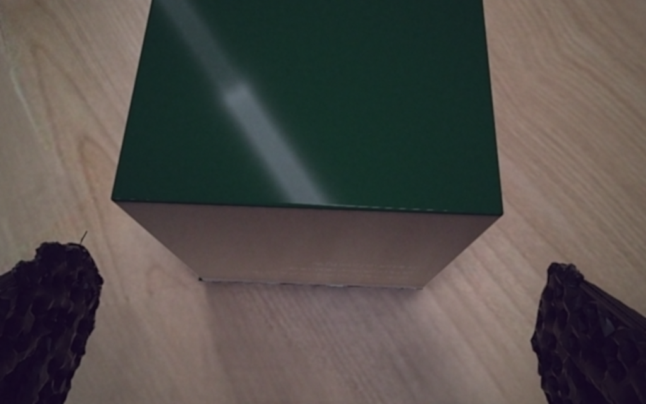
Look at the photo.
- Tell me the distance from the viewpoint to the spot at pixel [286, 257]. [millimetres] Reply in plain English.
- The spot at pixel [286, 257] is at a depth of 125 mm.
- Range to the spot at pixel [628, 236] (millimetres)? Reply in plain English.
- The estimated depth of the spot at pixel [628, 236] from the camera is 166 mm.
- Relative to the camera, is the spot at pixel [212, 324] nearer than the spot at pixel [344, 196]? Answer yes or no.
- No
